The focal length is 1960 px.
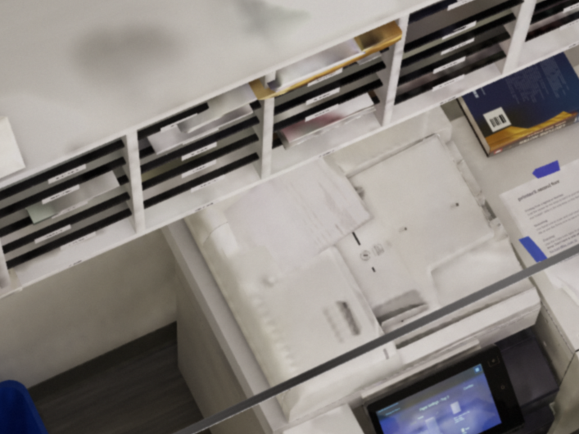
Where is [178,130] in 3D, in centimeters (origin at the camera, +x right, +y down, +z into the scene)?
(-18.1, -14.1, 320.4)

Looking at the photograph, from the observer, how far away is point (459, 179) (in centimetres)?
377.9

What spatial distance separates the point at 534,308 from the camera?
12.492 feet

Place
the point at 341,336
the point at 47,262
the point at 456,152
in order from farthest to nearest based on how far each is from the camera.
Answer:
the point at 456,152 → the point at 341,336 → the point at 47,262

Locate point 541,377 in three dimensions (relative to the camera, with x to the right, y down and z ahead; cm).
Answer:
(50.8, 32.2, 394.5)

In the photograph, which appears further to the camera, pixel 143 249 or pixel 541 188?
pixel 143 249

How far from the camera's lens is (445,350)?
3.767 m

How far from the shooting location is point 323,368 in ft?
6.293

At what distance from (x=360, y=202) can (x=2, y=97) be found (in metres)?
0.909

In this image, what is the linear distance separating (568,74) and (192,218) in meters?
0.843

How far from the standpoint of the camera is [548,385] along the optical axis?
394.4 centimetres

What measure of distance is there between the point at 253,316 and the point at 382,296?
9.88 inches

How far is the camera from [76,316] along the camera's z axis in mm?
4438

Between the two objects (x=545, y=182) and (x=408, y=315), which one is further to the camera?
(x=545, y=182)

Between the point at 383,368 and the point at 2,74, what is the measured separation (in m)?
0.996

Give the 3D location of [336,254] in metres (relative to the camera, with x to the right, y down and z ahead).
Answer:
(0.088, 0.071, 3.708)

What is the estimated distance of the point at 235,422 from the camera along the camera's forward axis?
14.012ft

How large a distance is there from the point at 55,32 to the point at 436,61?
705mm

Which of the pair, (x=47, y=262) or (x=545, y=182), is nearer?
(x=47, y=262)

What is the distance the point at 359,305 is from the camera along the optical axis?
3.662 metres

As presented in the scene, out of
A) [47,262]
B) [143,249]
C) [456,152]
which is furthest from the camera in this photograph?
[143,249]

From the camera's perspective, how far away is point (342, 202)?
12.298 feet

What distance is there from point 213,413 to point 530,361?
88.5cm
